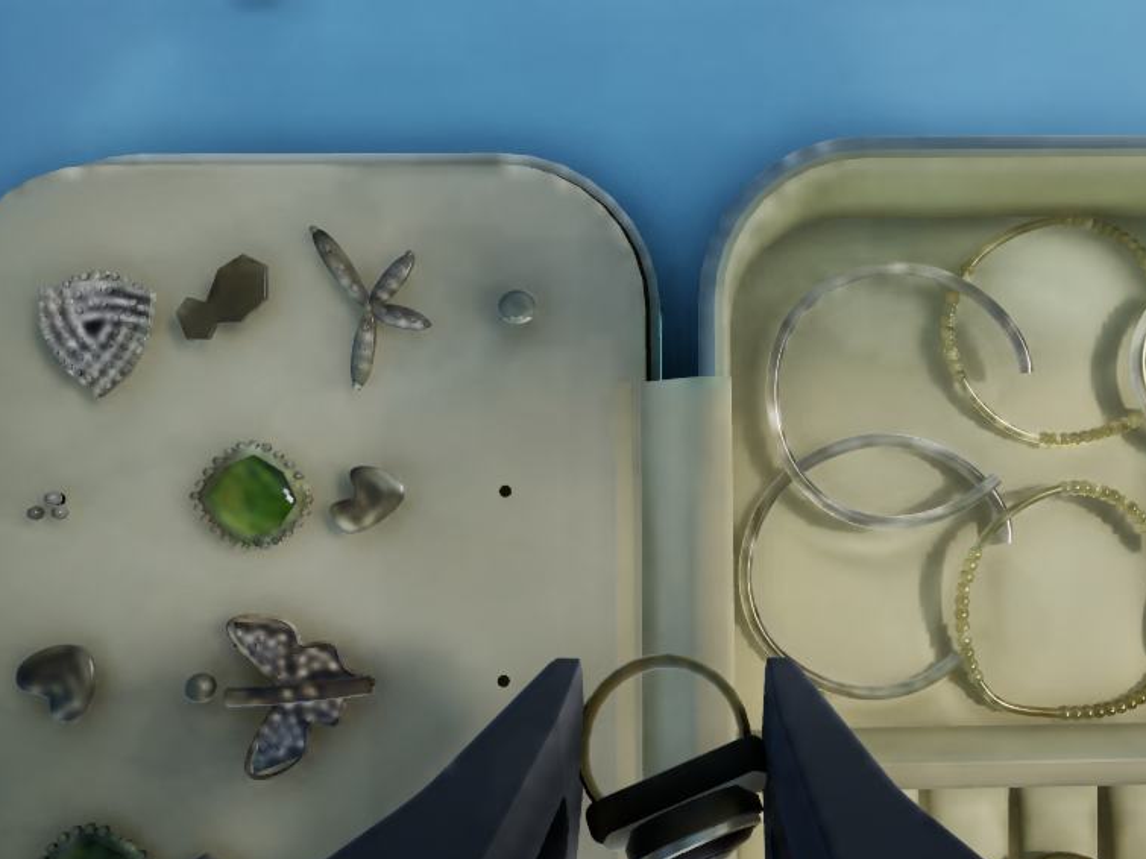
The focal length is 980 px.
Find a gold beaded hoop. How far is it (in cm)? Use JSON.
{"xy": [949, 324], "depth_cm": 16.6}
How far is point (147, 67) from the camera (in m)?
0.176
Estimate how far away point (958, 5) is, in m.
0.180
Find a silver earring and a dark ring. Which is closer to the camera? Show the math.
Silver earring: at (110, 342), depth ≈ 14.5 cm
Dark ring: at (700, 817), depth ≈ 9.9 cm
Comparison: 9.9 < 14.5
Closer: dark ring
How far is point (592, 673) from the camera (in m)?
0.146
